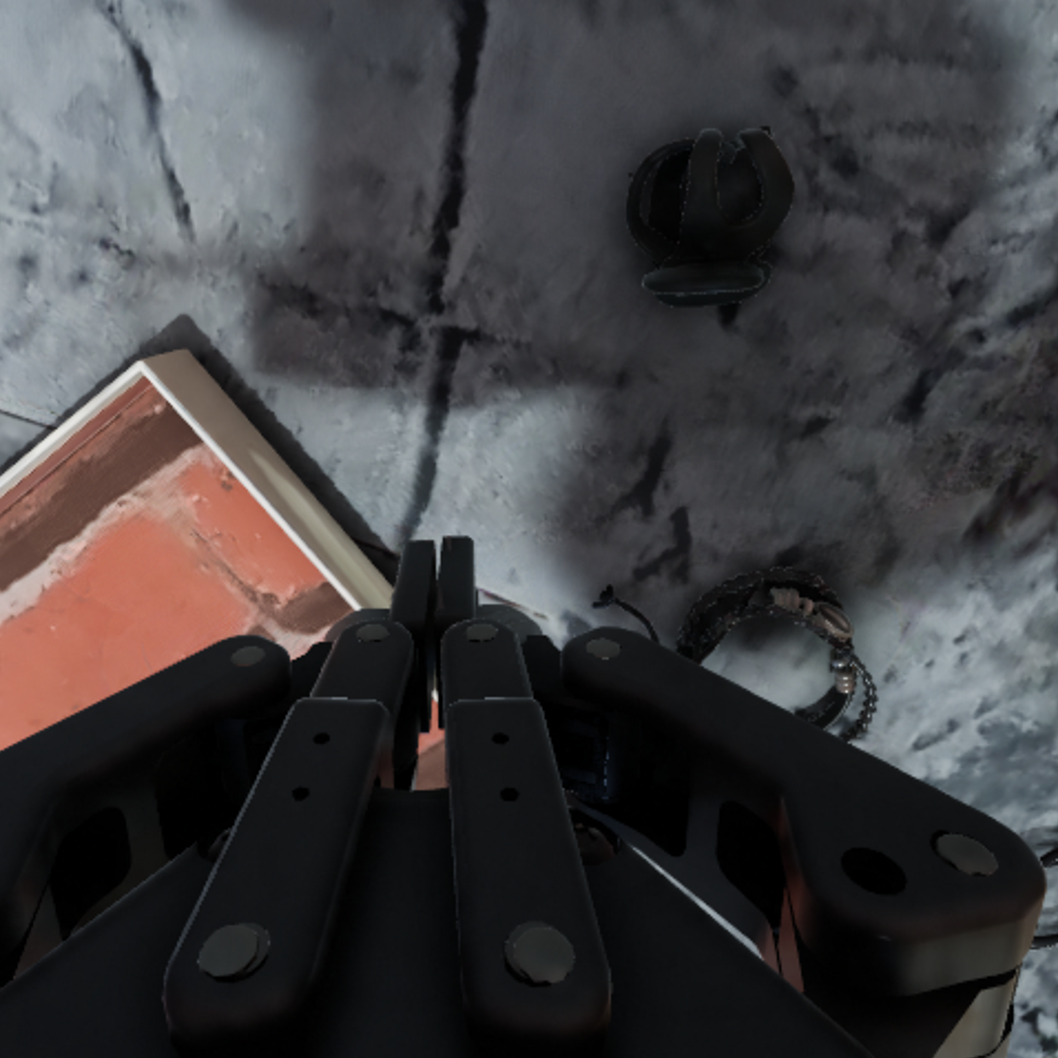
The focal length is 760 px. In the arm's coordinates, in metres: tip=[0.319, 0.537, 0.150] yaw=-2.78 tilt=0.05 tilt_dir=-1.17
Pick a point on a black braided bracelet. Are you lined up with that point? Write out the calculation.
Black braided bracelet: pixel (848, 667)
Going straight down, the gripper lands at: (452, 456)
Offset right in the picture ≈ 0.138 m
Offset up in the picture ≈ -0.076 m
Picture right, in the arm's axes = (cos(yaw), sin(yaw)) = (cos(-2.78), sin(-2.78)) = (-0.935, -0.354)
Picture up, in the arm's axes = (-sin(yaw), cos(yaw)) = (0.354, -0.935)
Move = offset right × picture right + offset up × picture up = 0.138 × (-0.935, -0.354) + (-0.076) × (0.354, -0.935) = (-0.156, 0.022) m
New position = tip + move = (0.319, 0.537) + (-0.156, 0.022) = (0.163, 0.559) m
Distance to move = √((-0.156)² + 0.022²) = 0.158 m
Lined up (within 0.02 m)? 0.158 ≥ 0.02, so no
